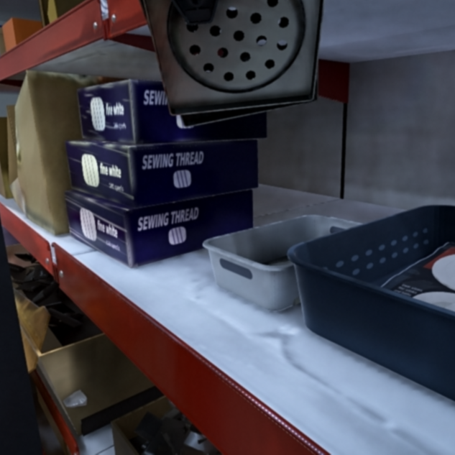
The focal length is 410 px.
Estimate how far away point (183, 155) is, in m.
0.53
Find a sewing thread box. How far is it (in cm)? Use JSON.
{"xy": [198, 223], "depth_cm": 57.2}
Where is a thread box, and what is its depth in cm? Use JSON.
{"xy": [190, 167], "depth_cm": 54.6}
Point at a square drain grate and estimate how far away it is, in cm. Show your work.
Position in the image: (185, 98)
Edge pixels: (155, 55), (318, 55)
Span in the image = 318 - 155 = 163 px
Actual span ≈ 10.0 cm
Distance from the camera = focal length * actual span / span in the image = 410 * 10.0 / 163 = 25.2 cm
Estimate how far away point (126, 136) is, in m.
0.51
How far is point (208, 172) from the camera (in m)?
0.57
